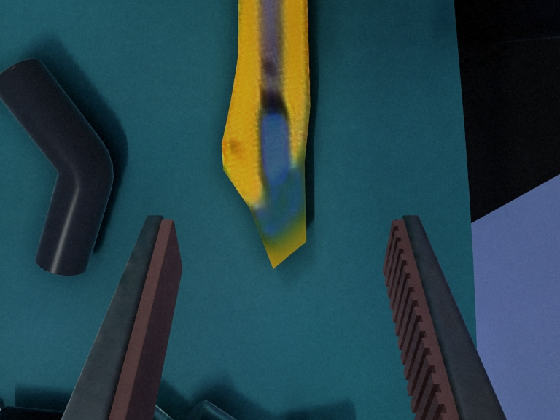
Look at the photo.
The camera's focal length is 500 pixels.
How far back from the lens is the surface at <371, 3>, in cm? 21.2 cm
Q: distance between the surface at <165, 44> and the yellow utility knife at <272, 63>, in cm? 4.8 cm
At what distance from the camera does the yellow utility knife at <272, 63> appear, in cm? 20.5 cm
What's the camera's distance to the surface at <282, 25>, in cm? 20.1 cm
